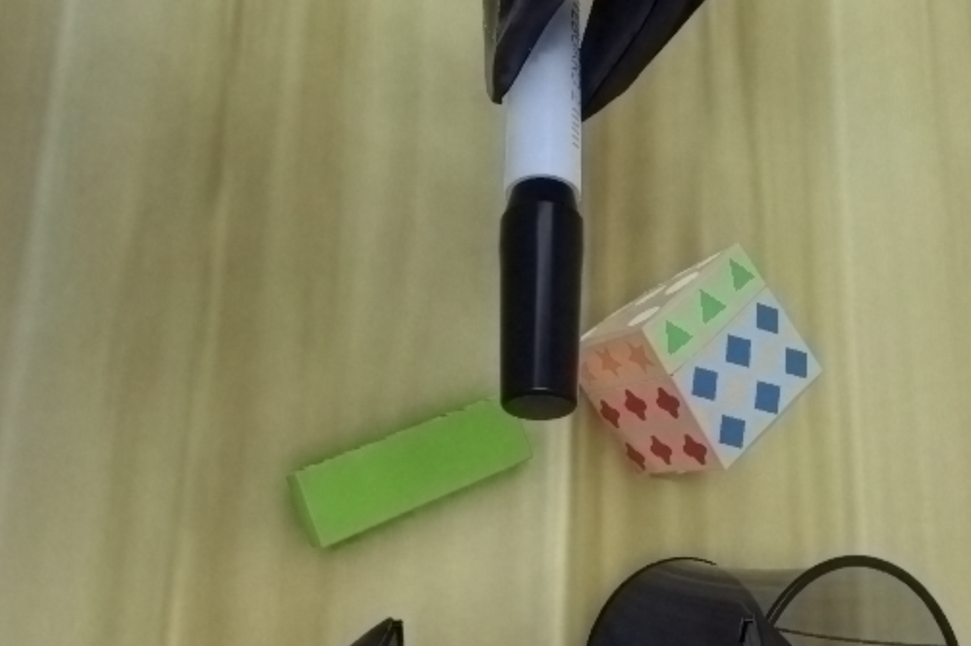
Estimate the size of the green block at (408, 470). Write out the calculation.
Physical size: about 7.4 cm
Edge pixels: (299, 513), (522, 427)
Size in pixels = sqrt((522 - 299)^2 + (513 - 427)^2) = 239 px
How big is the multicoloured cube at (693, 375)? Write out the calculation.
Physical size: about 7.5 cm
Edge pixels: (610, 430), (785, 315)
Size in pixels = sqrt((785 - 610)^2 + (430 - 315)^2) = 209 px
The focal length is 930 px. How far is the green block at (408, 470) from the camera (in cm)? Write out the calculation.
Distance from the camera = focal length * physical size / size in pixels = 930 * 7.4 / 239 = 28.8 cm
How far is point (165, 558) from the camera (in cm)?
25.9
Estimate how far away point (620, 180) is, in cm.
36.4
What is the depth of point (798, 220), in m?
0.41
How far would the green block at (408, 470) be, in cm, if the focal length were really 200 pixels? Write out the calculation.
Distance from the camera = focal length * physical size / size in pixels = 200 * 7.4 / 239 = 6.2 cm
